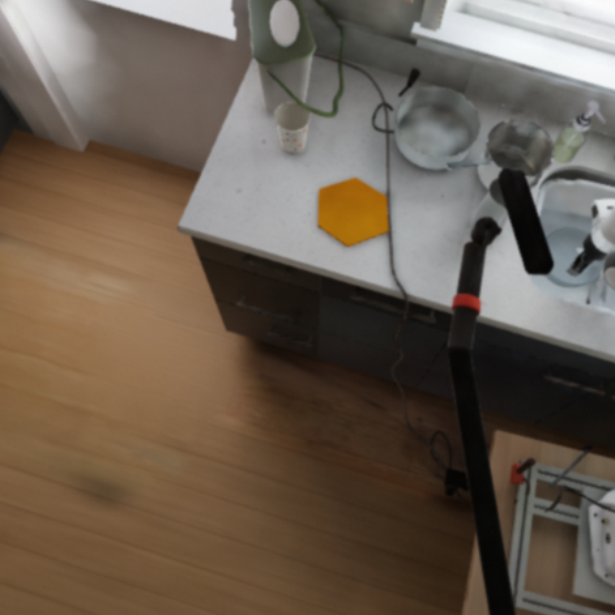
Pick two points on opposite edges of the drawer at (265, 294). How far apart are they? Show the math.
Actual size: about 36.1 cm
Edge pixels: (206, 278), (319, 310)
Apparent size = sqrt((319 - 206)^2 + (310 - 278)^2) = 117 px
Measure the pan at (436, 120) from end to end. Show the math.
Actual size: about 22.2 cm
Edge pixels: (395, 127), (480, 127)
Apparent size = 480 - 395 = 85 px
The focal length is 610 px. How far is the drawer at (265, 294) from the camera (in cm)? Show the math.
Depth = focal length * actual size / apparent size = 610 * 36.1 / 117 = 188.2 cm
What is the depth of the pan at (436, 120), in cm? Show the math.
Depth = focal length * actual size / apparent size = 610 * 22.2 / 85 = 159.3 cm
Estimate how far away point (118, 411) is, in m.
2.26
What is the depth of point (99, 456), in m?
2.21
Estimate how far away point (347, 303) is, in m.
1.69
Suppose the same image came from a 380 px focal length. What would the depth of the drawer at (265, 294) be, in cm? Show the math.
Depth = focal length * actual size / apparent size = 380 * 36.1 / 117 = 117.2 cm
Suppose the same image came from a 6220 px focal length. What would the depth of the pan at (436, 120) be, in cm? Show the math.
Depth = focal length * actual size / apparent size = 6220 * 22.2 / 85 = 1624.5 cm
